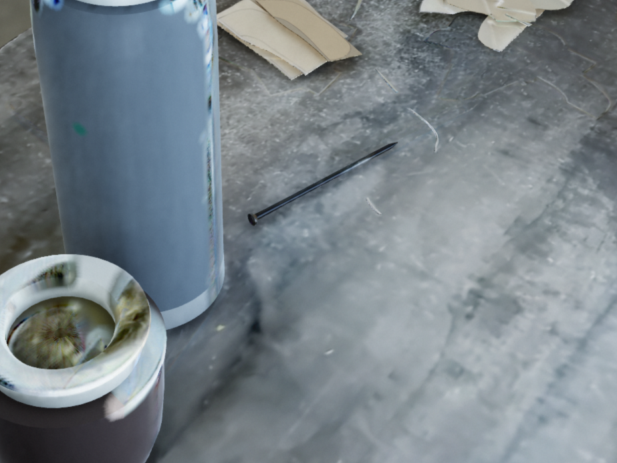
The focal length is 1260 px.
Input: In this picture, how far from the camera is the dark steel nail seen at (300, 193)? Give it in centimetres. Digits only.
Output: 84.8
Input: How far into the scene is the point at (292, 313), counting from the camera? Give it in centimetres. Digits only.
Output: 78.2
Input: What's the range from the camera to the tan cardboard strip seen at (292, 16)? Give it in centimetres. Digits only.
Output: 98.3
Input: What's the distance to the point at (401, 217) from the camera position? Give it in centimetres. Digits only.
Output: 84.4
